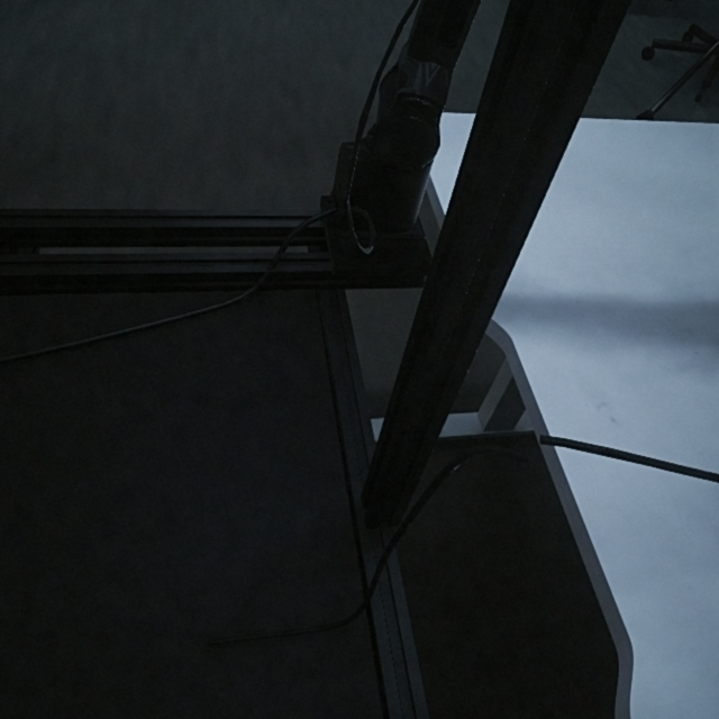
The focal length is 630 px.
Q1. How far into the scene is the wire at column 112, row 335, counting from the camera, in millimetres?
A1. 615

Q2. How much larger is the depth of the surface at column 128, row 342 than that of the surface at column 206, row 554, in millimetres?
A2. 119

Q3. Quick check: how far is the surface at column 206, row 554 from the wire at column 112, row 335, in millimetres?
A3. 243

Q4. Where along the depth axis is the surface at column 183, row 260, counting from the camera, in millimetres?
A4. 667

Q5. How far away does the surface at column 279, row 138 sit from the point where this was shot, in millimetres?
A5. 2156

